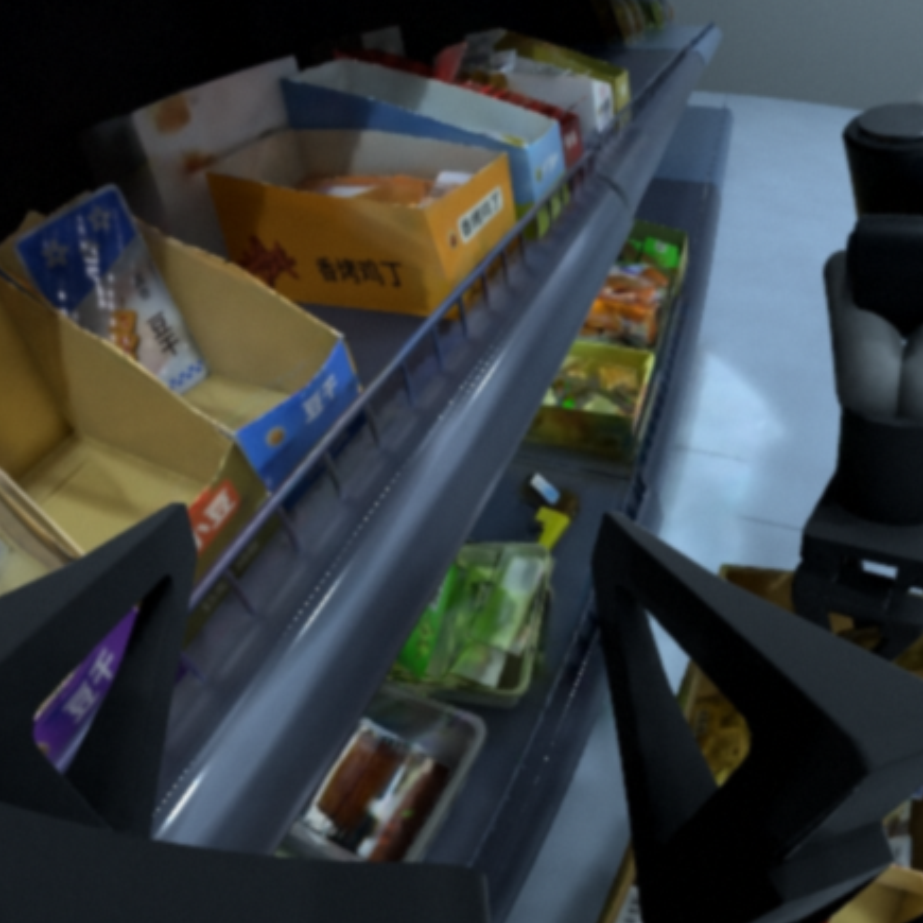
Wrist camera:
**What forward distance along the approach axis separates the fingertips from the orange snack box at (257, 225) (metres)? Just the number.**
0.298

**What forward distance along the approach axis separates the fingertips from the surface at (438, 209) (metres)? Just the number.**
0.234

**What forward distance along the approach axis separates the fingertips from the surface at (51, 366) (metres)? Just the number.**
0.171

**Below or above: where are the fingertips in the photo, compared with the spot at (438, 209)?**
below

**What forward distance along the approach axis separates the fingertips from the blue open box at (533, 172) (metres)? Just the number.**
0.327

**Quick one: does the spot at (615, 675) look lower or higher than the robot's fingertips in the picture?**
lower

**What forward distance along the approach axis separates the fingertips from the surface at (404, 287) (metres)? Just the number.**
0.245

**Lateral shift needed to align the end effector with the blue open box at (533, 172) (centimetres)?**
8.8 to the right

